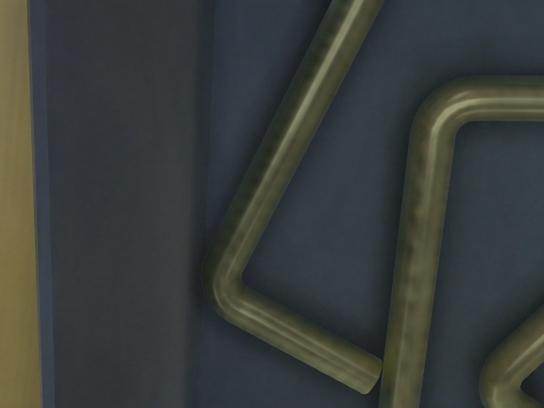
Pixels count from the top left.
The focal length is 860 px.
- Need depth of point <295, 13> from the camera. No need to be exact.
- 10 cm
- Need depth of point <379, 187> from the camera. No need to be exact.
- 11 cm
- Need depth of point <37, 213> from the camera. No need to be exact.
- 6 cm
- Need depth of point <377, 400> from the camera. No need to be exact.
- 12 cm
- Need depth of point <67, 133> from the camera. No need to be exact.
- 6 cm
